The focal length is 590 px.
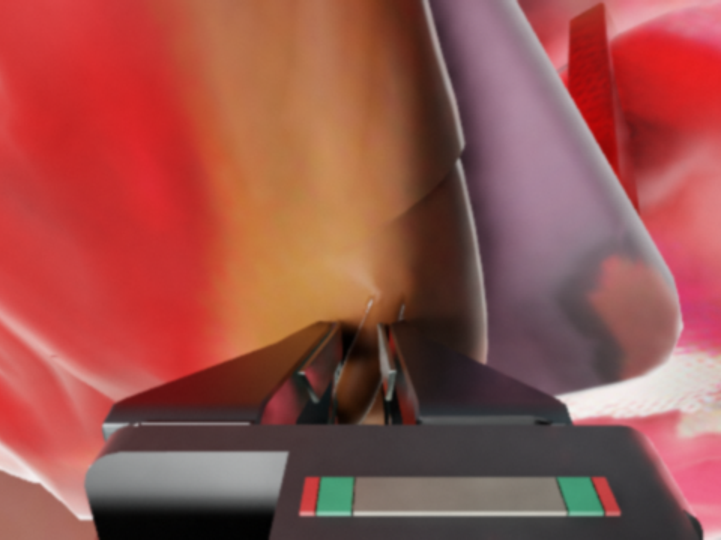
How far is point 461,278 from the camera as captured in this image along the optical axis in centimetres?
15.8

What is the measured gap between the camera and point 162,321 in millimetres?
172

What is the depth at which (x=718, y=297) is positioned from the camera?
40.0 centimetres

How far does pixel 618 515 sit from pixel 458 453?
0.059 feet

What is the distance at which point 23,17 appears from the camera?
121mm

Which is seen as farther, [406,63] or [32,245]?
[32,245]

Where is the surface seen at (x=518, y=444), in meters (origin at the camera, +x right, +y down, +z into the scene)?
(0.019, 0.021, 0.070)

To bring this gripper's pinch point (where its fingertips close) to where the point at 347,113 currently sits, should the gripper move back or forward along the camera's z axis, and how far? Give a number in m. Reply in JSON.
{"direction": "back", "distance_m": 0.030}

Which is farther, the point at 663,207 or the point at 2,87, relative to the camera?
the point at 663,207

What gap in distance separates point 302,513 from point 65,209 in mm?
122

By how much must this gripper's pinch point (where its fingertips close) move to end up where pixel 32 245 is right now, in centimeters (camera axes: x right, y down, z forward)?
(-9.2, -2.7, 1.3)

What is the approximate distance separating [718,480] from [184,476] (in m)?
0.62

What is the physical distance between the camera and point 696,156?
38.2 cm

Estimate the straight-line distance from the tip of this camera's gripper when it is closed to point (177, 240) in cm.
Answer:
5.6

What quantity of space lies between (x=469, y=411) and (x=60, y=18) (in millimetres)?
110

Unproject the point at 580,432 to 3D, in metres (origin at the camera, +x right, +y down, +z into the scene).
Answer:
(0.027, 0.020, 0.072)

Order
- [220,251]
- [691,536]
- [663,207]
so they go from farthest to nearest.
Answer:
[663,207] > [220,251] > [691,536]

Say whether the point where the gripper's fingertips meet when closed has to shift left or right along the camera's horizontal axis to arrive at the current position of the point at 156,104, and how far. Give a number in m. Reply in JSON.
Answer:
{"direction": "left", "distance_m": 0.045}

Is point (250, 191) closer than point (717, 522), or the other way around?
point (250, 191)

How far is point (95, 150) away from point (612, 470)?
0.421 feet

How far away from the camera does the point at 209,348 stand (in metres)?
0.18

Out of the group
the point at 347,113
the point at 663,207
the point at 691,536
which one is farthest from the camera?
the point at 663,207

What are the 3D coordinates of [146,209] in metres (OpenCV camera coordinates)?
(-0.053, -0.015, 0.151)

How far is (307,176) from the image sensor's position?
0.14m

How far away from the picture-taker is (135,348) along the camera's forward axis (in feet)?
0.60

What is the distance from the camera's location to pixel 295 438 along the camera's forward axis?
73mm

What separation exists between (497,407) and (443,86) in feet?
0.28
